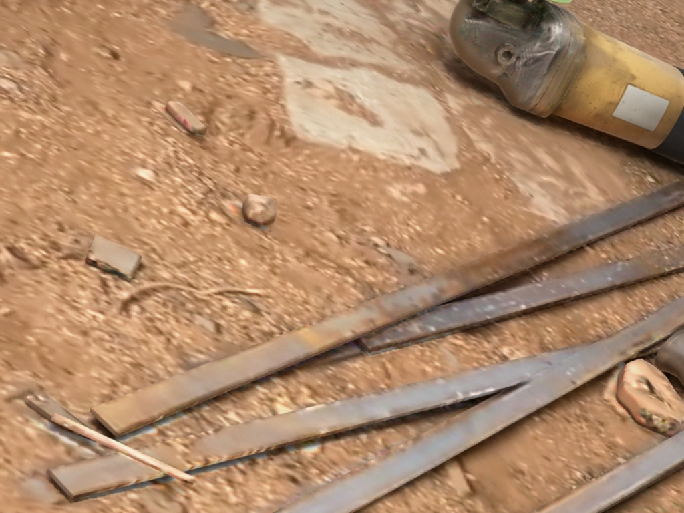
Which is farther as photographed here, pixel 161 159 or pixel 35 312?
pixel 161 159

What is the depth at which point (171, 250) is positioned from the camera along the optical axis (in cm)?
118.2

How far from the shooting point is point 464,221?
1368 millimetres

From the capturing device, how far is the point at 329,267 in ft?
4.106

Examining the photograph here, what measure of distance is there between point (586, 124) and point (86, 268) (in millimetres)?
548

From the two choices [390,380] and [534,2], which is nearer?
[390,380]

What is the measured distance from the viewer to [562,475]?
46.11 inches

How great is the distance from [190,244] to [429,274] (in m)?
0.172

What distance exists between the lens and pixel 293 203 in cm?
130.1

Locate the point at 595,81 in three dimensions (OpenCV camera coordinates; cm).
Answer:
(18.2, -12.6, 153.6)

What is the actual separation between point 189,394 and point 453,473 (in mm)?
158

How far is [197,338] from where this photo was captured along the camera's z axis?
1.118 meters

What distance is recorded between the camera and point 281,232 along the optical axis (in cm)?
126.5

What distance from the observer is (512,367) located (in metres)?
1.225

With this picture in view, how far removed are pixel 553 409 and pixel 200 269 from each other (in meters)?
0.221

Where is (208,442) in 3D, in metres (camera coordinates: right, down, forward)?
(-0.064, 0.089, 1.022)

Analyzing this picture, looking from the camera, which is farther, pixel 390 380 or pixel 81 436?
pixel 390 380
